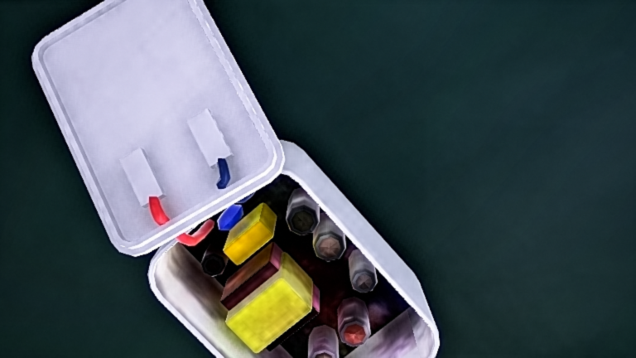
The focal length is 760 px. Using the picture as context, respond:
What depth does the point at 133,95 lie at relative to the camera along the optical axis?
0.417 feet

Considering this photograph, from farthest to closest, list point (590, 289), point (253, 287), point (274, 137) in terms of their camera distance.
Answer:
1. point (590, 289)
2. point (253, 287)
3. point (274, 137)

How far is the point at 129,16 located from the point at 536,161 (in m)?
0.08

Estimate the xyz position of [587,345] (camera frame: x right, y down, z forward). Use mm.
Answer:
(60, 37, 168)

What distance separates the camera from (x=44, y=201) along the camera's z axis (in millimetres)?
155

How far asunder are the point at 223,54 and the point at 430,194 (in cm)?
5.5

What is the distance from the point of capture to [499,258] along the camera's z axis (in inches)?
6.35

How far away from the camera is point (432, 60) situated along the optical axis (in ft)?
0.48

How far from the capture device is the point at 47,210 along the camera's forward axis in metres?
0.16

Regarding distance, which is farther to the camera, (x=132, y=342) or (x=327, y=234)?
(x=132, y=342)

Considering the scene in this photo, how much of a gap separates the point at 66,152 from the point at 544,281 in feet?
0.34

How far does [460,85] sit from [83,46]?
0.07 meters

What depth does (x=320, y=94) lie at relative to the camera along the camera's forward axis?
5.89 inches

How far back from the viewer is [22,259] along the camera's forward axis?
0.522ft

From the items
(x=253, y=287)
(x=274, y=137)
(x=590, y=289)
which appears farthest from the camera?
(x=590, y=289)

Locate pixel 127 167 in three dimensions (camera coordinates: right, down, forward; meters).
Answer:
(-0.031, -0.002, 0.123)

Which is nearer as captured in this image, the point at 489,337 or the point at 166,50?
the point at 166,50

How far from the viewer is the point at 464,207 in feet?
0.52

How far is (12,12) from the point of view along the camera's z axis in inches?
5.65

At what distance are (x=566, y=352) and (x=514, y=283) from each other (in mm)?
22

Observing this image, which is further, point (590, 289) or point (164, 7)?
point (590, 289)

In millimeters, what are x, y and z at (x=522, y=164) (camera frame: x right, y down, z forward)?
(42, -3, 155)

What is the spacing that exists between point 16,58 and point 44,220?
0.03 metres
